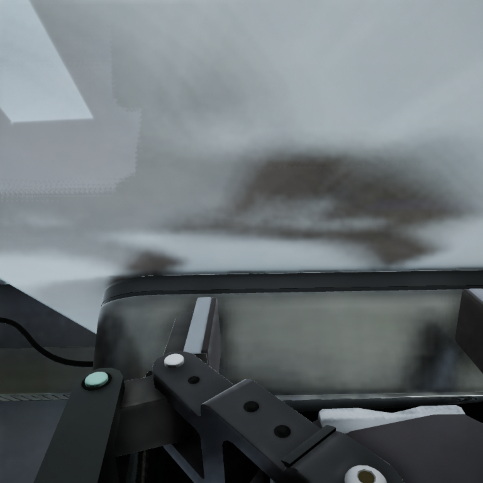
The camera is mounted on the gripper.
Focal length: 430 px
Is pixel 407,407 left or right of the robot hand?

right

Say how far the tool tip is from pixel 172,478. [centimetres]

14.9

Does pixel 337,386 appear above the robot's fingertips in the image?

no

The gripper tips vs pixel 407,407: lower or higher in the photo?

higher

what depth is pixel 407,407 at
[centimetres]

26.9

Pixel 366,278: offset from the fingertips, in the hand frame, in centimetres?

right: 1.5; up: 0.7; forward: 0.6

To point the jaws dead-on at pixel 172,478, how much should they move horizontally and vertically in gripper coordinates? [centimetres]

left: 7.4; down: 12.6

